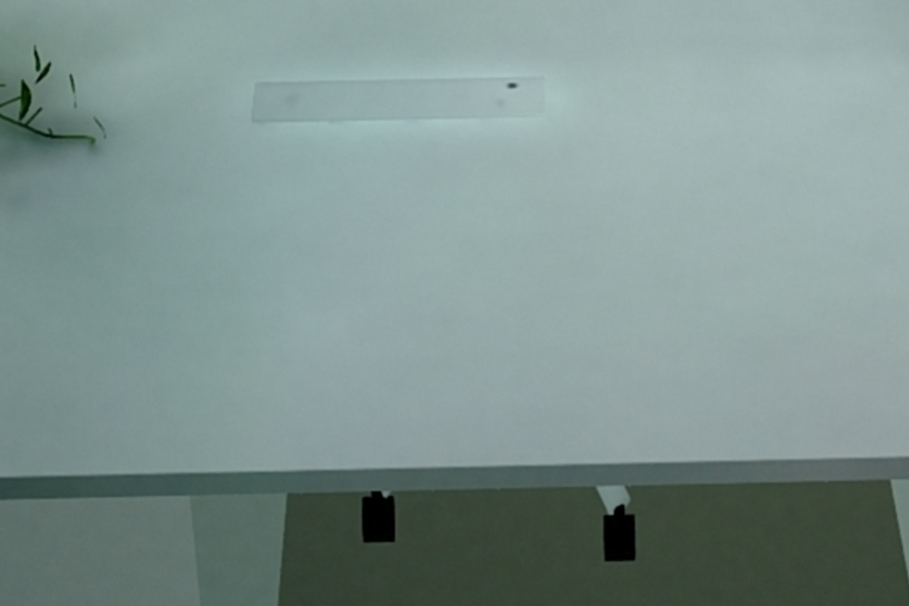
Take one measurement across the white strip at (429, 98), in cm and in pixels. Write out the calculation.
True size ~ 29.1 cm
Endpoints: (253, 102), (545, 96)
Size in the image = sqrt((545 - 253)**2 + (102 - 96)**2) = 292 px
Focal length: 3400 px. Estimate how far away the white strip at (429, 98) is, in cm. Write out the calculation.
Depth = focal length * true size / size in the image = 3400 * 29.1 / 292 = 338.8 cm
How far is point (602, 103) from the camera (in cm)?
340.5
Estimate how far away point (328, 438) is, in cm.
294.8
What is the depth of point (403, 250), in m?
3.186
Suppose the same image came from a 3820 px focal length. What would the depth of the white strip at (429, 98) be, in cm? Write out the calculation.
Depth = focal length * true size / size in the image = 3820 * 29.1 / 292 = 380.7 cm
